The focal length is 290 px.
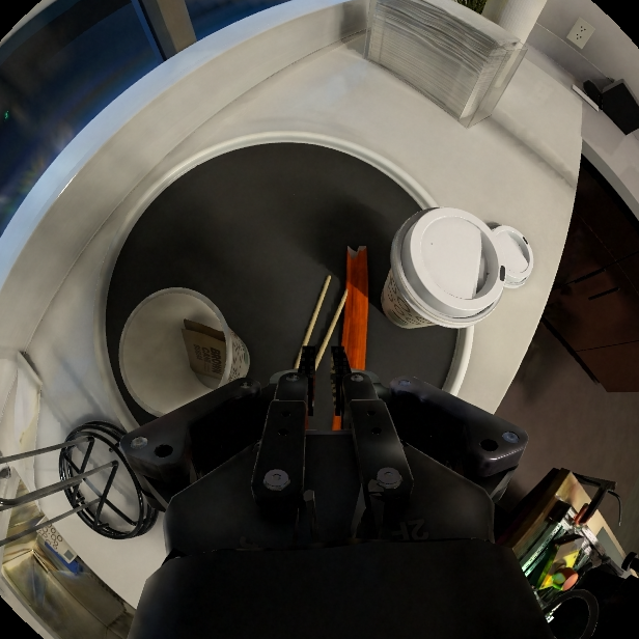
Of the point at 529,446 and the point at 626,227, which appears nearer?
the point at 626,227

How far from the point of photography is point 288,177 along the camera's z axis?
326 mm

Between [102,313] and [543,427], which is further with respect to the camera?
[543,427]

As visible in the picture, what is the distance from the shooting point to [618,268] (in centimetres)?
58.7

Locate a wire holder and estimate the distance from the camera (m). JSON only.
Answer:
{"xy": [99, 425], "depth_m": 0.267}

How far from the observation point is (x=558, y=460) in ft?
3.49

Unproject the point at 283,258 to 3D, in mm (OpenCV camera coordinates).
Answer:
(-38, -65, 306)

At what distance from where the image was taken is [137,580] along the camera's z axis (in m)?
0.24

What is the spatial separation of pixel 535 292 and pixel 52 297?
714mm

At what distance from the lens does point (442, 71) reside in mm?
325

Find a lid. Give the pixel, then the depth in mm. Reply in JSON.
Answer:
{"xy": [462, 256], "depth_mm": 175}

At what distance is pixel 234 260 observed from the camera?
1.001 feet

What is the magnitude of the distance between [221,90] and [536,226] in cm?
54.0

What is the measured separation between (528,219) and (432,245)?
316 mm

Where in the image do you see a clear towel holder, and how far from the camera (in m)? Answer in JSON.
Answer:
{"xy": [490, 90], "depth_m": 0.292}

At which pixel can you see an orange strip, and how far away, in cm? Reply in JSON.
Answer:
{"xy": [351, 336], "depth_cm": 28.3}

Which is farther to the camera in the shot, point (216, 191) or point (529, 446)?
point (529, 446)

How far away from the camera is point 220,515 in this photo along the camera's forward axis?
0.05 meters

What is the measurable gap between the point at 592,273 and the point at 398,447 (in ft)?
3.68

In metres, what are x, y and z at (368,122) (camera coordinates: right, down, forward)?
(0.076, -0.302, 0.370)

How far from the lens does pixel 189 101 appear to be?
1.028 feet
